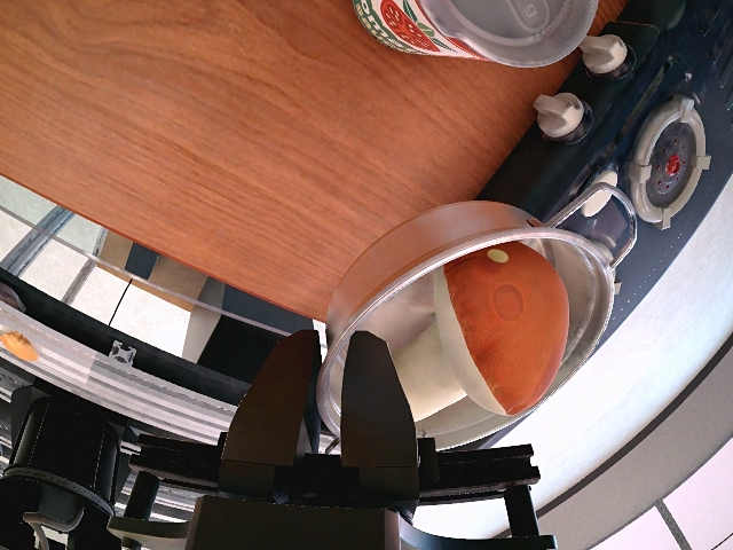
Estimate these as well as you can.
distance camera the surface at <665, 149>
Give it in m. Round it. Just the number.
0.16
I'd like to know the distance between the surface at <422, 374> and the surface at <355, 94>. Give it in m. Round it. Just the number.
0.13
Guess how far the surface at <422, 374> is from the lens. Give it in m. Round it. Just the number.
0.12
Estimate how far from the lens the surface at <284, 30> is. Give it in m. Round it. Just the number.
0.14
Work out how much farther the surface at <195, 437> lies from the camera than the surface at <355, 94> does. Give it in m. Round it. Just the number.
0.11
